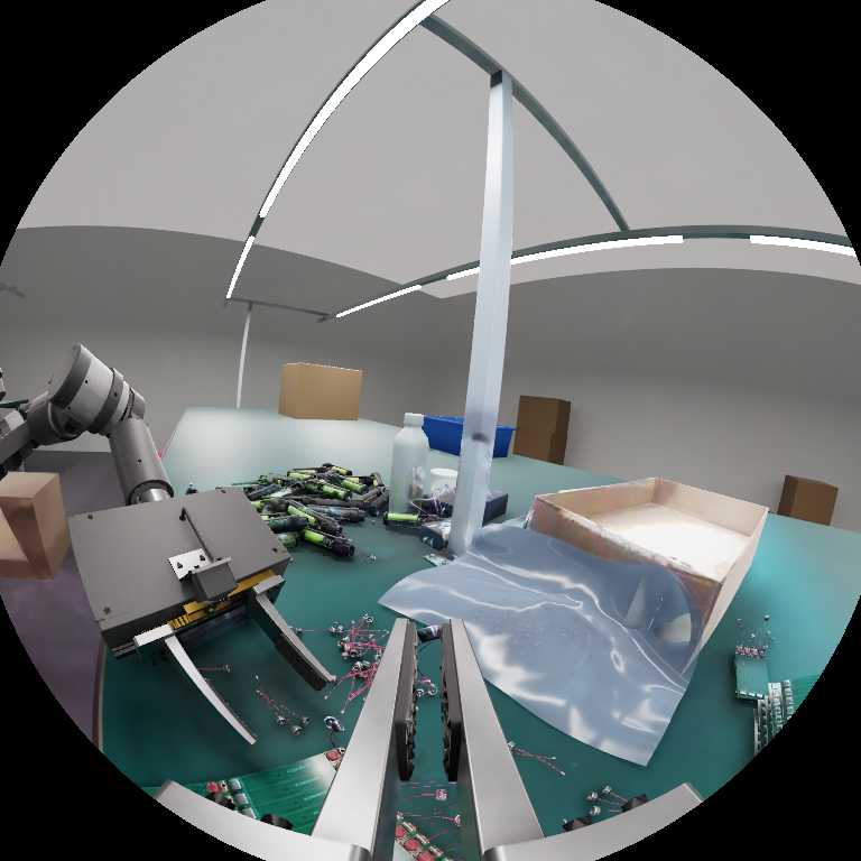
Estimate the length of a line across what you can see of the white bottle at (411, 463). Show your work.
Physical size ≈ 6.4 cm
Edges: (391, 461), (426, 465)
Apparent size = √((426 − 391)² + (465 − 461)²) = 35 px
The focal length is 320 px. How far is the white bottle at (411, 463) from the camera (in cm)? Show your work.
Distance = focal length × physical size ÷ apparent size = 320 × 6.4 ÷ 35 = 58.5 cm
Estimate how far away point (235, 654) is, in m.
0.19
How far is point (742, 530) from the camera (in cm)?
36.8
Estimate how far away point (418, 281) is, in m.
1.78
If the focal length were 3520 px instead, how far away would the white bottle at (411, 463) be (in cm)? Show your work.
Distance = focal length × physical size ÷ apparent size = 3520 × 6.4 ÷ 35 = 643.7 cm
